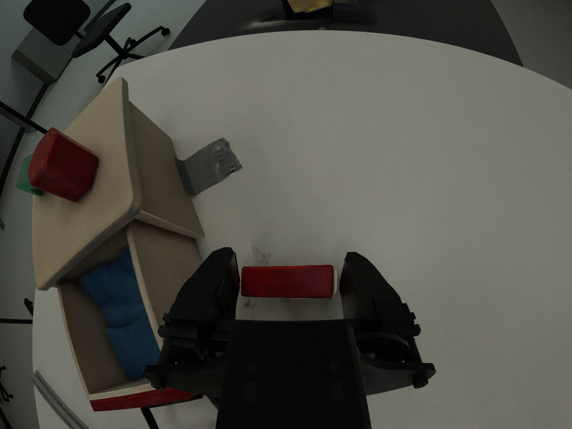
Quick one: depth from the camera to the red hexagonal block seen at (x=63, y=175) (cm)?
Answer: 11.8 centimeters
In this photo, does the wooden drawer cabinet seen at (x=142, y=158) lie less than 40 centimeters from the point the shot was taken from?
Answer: yes
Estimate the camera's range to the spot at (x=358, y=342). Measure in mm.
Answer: 67 millimeters
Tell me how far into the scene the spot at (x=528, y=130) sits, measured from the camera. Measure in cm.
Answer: 18.0 centimeters
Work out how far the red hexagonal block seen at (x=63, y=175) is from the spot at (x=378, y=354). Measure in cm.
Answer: 19.3 centimeters
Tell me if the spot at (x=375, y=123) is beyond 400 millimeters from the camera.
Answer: no
